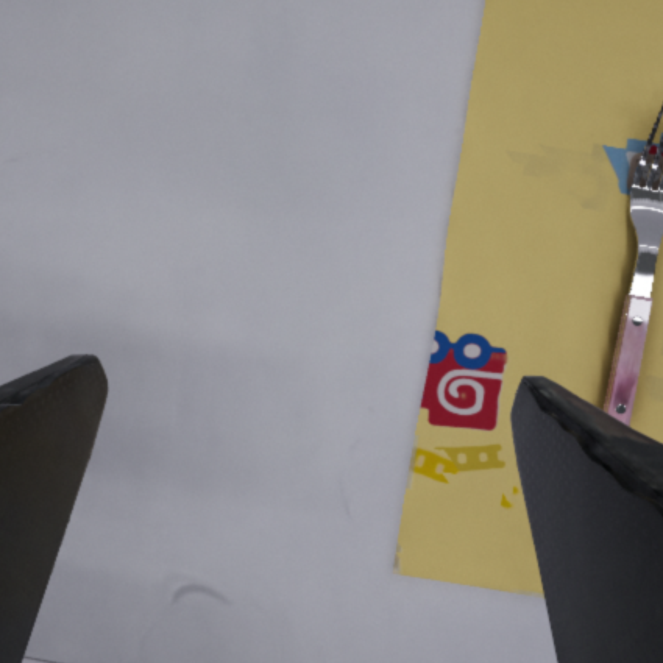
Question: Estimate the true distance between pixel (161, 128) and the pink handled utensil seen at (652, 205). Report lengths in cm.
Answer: 26.2

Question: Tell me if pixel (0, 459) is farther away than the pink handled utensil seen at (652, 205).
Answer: Nope

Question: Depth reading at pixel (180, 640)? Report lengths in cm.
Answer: 36.5

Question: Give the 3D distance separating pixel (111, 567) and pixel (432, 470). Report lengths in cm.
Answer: 18.2

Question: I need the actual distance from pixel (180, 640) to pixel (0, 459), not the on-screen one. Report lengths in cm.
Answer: 30.2

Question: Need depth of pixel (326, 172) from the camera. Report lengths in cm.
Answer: 36.1

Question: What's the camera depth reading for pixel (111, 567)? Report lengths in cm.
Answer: 36.6

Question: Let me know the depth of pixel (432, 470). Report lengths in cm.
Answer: 36.0

